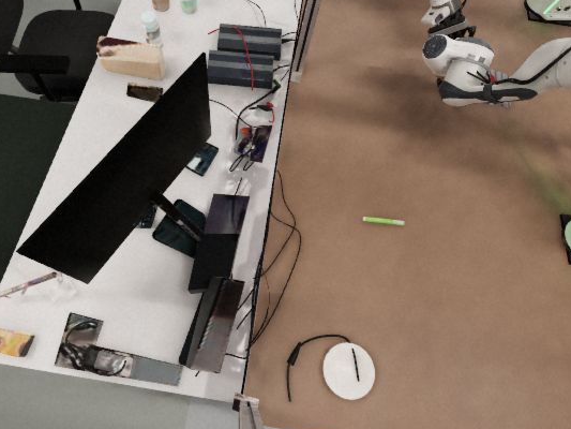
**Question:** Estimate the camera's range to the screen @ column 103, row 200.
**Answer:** 0.771 metres

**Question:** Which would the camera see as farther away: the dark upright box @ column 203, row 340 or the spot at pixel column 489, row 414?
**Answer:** the spot at pixel column 489, row 414

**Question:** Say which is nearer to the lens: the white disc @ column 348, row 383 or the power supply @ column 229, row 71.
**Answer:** the white disc

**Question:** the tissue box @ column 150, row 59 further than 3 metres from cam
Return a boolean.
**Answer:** false

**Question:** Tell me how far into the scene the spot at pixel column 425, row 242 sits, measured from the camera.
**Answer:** 1.263 metres

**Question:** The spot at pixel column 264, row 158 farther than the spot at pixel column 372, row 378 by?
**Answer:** 0.224 metres

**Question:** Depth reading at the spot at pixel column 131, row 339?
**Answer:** 1.053 metres

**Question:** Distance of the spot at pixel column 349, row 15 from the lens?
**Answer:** 1.592 metres

